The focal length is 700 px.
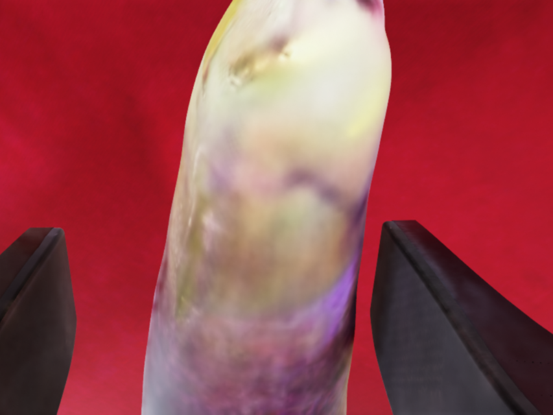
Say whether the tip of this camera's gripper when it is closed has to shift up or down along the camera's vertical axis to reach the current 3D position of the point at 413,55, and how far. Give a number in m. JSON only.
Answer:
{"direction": "up", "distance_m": 0.058}

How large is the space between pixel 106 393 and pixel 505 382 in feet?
1.220

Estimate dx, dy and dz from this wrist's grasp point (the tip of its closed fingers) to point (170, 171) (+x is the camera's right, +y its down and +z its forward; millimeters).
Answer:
(-32, -24, 150)

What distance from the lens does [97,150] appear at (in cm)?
26.8

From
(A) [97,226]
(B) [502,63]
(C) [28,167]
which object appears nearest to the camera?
(B) [502,63]

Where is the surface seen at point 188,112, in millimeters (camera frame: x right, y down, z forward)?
(-12, -13, 97)

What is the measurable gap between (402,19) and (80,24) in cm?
10.4

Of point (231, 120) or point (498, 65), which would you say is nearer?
point (231, 120)

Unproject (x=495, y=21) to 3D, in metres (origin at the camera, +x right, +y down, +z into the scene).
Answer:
(0.064, -0.054, 0.206)

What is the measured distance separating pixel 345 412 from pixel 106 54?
0.153 metres

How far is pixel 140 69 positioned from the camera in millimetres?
238

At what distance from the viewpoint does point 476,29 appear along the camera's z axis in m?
0.209

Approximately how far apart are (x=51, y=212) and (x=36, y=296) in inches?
8.30

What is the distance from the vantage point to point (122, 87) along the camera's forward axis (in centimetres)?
24.4

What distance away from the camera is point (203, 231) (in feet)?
0.320

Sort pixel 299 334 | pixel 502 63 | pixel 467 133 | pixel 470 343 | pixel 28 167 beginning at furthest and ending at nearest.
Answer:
pixel 28 167, pixel 467 133, pixel 502 63, pixel 299 334, pixel 470 343

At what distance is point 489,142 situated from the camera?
9.36 inches

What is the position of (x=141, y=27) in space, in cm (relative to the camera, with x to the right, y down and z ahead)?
(-4.4, -5.8, 22.5)

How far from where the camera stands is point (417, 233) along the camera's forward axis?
11.1 cm

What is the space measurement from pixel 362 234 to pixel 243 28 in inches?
1.40

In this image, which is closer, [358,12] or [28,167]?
[358,12]

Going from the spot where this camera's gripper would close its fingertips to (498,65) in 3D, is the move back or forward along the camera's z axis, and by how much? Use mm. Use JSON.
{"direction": "forward", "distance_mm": 95}

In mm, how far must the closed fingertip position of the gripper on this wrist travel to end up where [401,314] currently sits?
32

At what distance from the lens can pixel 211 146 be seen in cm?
9.1

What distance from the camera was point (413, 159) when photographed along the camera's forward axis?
248 millimetres
